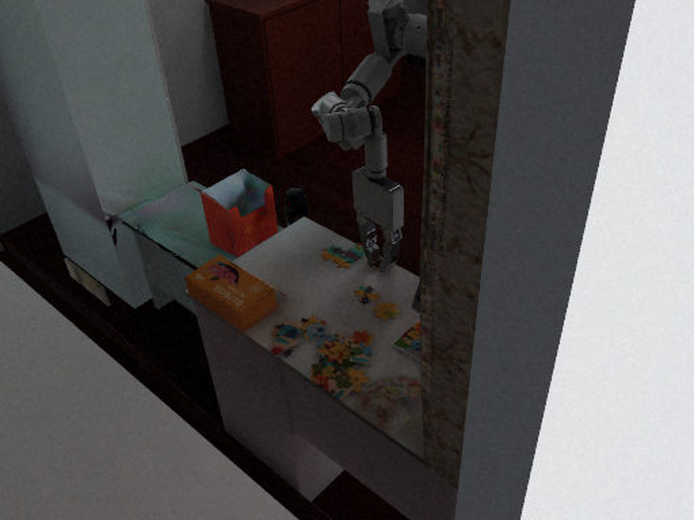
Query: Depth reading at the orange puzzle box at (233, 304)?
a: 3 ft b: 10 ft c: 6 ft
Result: c
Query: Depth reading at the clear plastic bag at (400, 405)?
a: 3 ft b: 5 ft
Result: b
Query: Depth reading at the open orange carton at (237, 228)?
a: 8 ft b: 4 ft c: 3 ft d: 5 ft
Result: a
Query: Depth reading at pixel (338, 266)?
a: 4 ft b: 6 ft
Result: b
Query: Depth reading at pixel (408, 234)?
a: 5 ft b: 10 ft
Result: b
